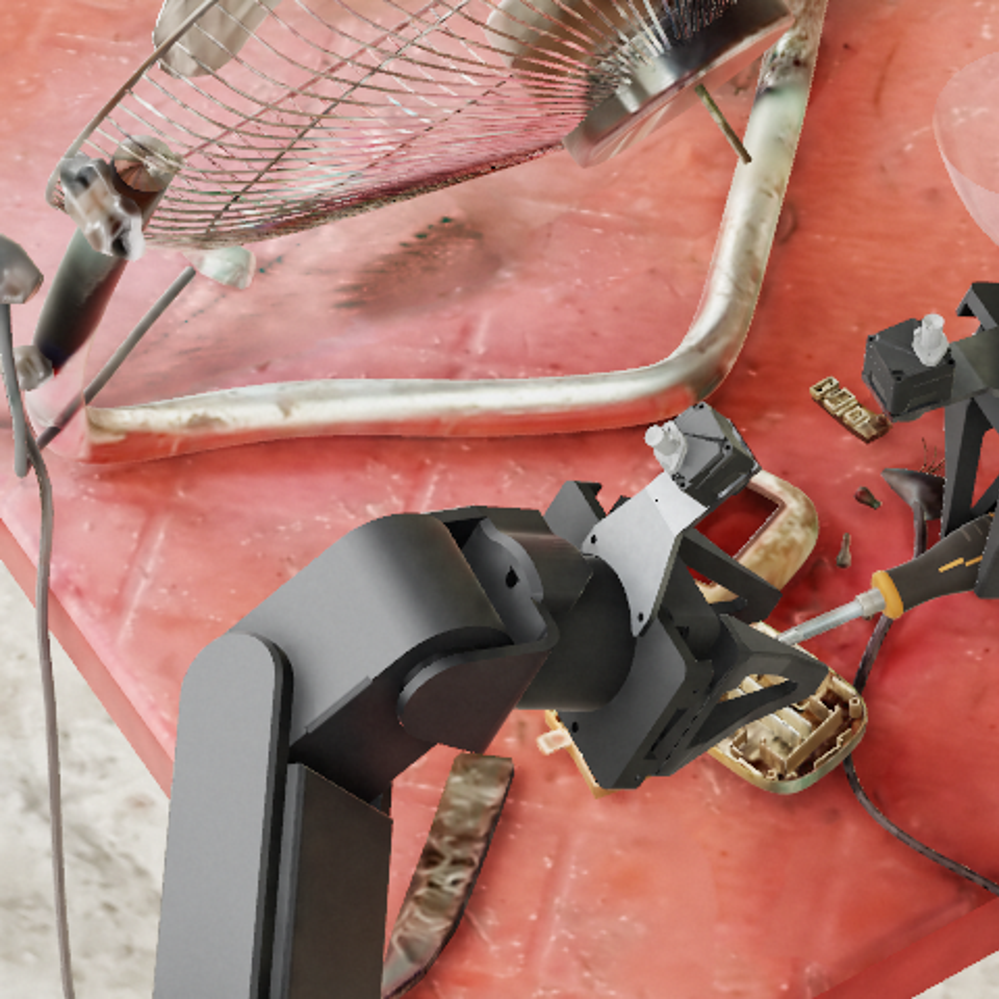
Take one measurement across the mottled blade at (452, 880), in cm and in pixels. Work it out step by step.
Real size ≈ 2.4 cm
Endpoints: (416, 867), (474, 888)
Size in pixels = √((474 − 416)² + (888 − 867)²) = 62 px
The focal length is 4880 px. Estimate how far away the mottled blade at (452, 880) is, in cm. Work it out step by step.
Depth = focal length × real size / size in pixels = 4880 × 2.4 / 62 = 188.9 cm
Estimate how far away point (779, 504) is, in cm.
199.9
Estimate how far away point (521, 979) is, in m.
1.866
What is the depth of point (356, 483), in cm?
202.5
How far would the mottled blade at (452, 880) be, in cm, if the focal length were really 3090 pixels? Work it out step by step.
Depth = focal length × real size / size in pixels = 3090 × 2.4 / 62 = 119.6 cm
